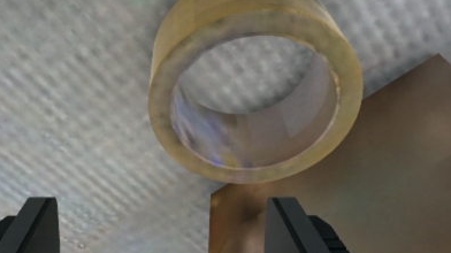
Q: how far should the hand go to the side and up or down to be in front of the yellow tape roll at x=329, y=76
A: 7.9 centimeters to the right and 2.3 centimeters up
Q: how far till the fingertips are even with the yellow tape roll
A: about 9.5 centimeters
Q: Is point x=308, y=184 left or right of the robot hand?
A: right
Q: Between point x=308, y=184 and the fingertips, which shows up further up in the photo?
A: point x=308, y=184
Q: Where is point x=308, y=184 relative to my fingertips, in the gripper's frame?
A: 8.0 centimeters to the right, 4.2 centimeters down and 11.4 centimeters forward
